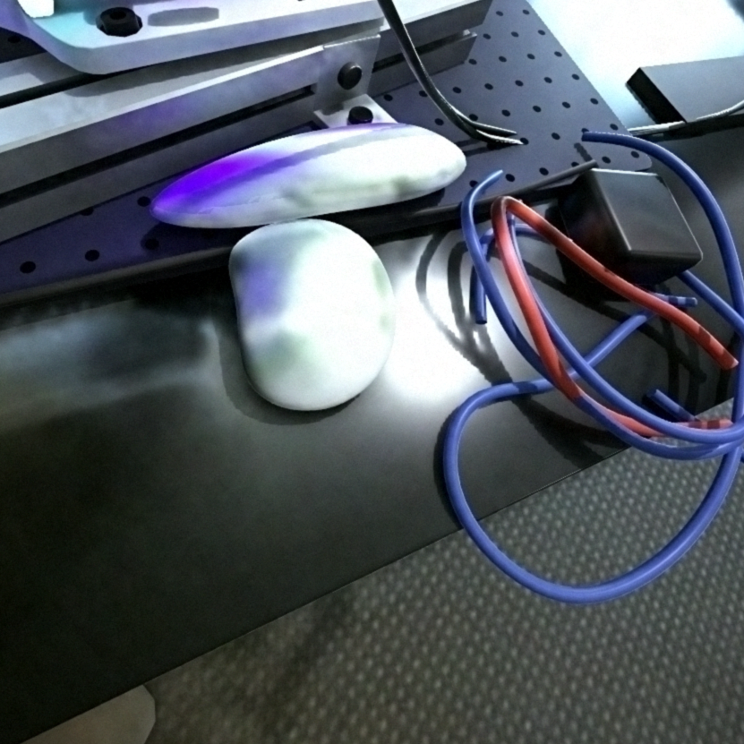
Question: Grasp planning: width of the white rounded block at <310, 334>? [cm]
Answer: 7.1 centimetres

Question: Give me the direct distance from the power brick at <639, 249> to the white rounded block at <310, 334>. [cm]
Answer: 17.6 centimetres

